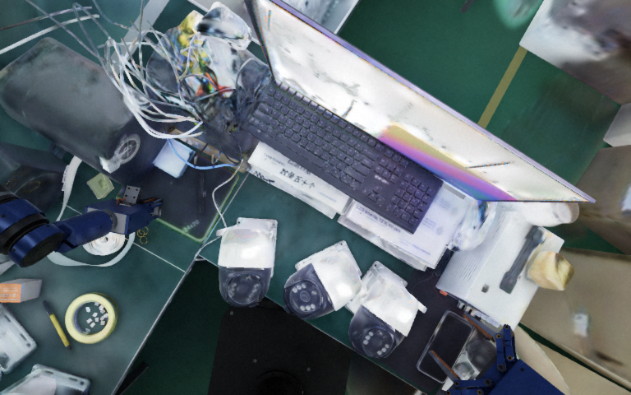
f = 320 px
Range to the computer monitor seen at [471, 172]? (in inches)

approximately 22.9 in

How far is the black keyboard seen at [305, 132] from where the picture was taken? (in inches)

approximately 27.8 in

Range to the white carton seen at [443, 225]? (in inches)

approximately 28.8 in

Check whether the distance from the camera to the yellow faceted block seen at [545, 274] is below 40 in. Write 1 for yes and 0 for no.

1

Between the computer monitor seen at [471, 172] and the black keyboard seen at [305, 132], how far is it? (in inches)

approximately 13.6 in

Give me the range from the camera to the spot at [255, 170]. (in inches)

approximately 30.5 in

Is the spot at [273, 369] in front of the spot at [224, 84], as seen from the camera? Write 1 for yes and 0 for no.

0

